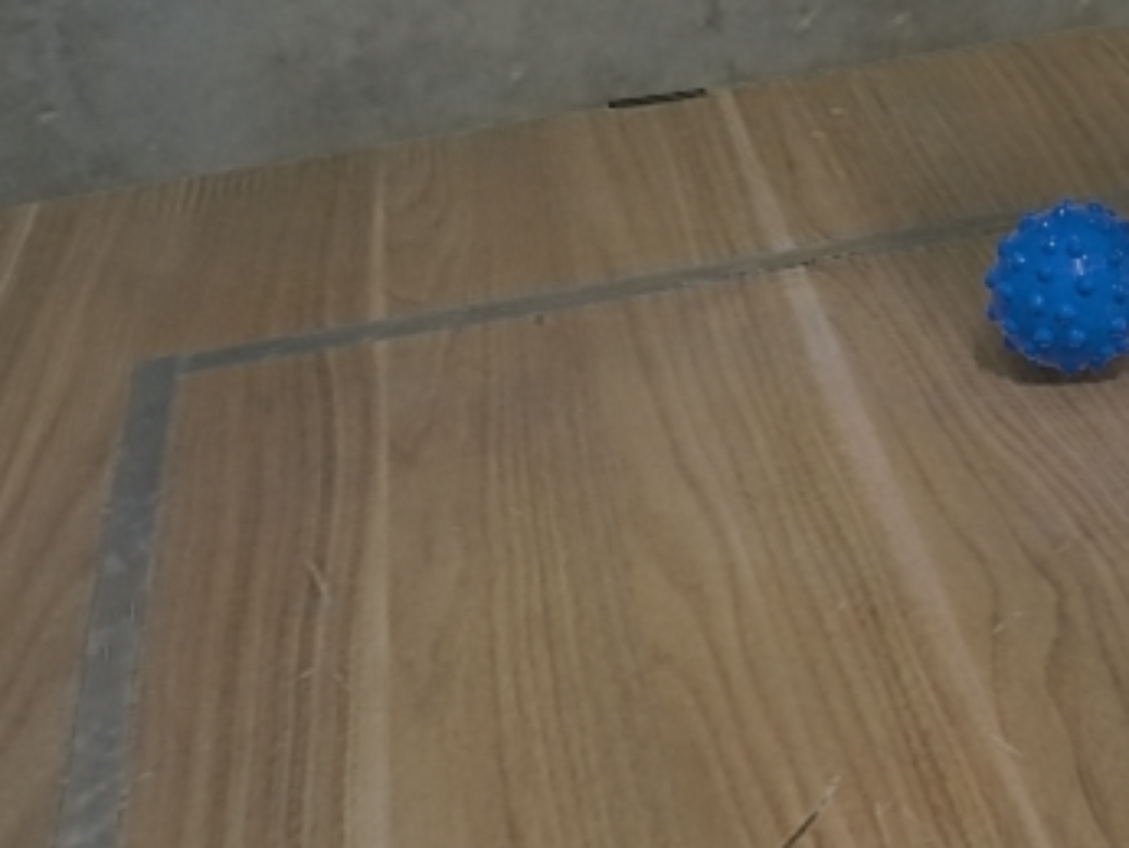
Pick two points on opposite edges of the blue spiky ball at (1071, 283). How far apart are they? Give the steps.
Real size ≈ 5.9 cm
Opposite edges: (1053, 366), (1089, 203)
Size in the image = √((1089 - 1053)² + (366 - 203)²) = 167 px
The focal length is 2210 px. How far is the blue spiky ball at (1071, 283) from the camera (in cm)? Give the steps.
Depth = focal length · real size / size in the image = 2210 · 5.9 / 167 = 78.1 cm
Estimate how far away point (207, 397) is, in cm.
87.4
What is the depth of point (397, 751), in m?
0.652
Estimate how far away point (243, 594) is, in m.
0.740
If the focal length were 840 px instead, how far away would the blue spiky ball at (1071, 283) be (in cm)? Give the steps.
Depth = focal length · real size / size in the image = 840 · 5.9 / 167 = 29.7 cm
